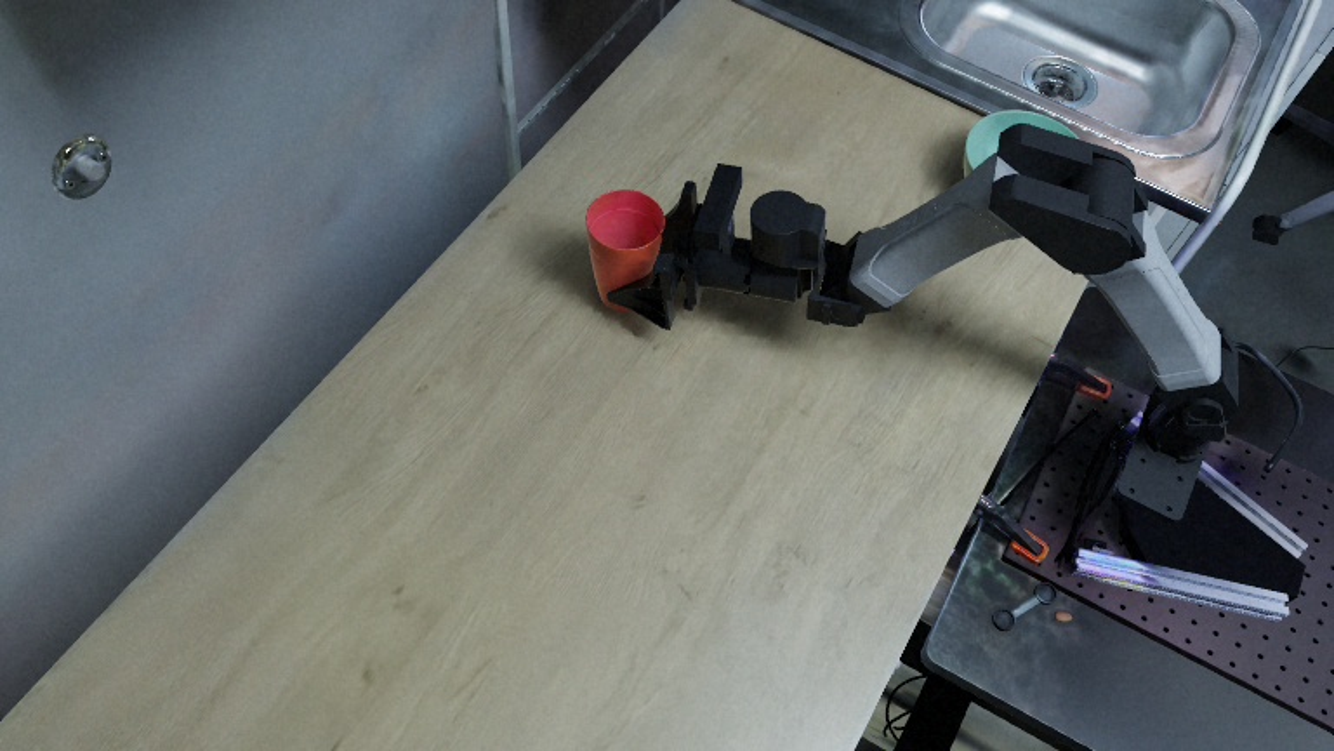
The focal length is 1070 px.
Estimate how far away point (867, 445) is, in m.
1.135
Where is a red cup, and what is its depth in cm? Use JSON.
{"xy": [638, 219], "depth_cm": 115.7}
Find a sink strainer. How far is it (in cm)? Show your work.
Position in the image: (1060, 84)
Endpoints: (1033, 75), (1083, 92)
Size in the image = √((1083 - 1033)² + (92 - 75)²) = 53 px
True size ≈ 8.0 cm
Depth = focal length · true size / size in the image = 1070 · 8.0 / 53 = 161.5 cm
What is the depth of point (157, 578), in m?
1.015
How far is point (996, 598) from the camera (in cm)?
122.9
